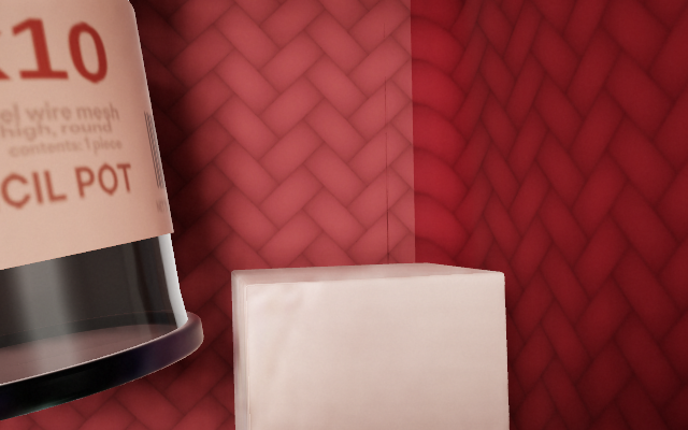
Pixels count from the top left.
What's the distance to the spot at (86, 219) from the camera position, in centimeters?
Maybe 13.4 centimeters.
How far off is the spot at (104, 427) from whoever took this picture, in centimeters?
The spot at (104, 427) sits about 20.4 centimeters away.
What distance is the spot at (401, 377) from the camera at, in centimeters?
The spot at (401, 377) sits about 16.3 centimeters away.
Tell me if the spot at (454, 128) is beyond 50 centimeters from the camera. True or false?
false
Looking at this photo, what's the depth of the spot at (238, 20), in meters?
It's roughly 0.213 meters from the lens.
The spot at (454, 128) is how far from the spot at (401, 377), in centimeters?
Close to 8.4 centimeters.
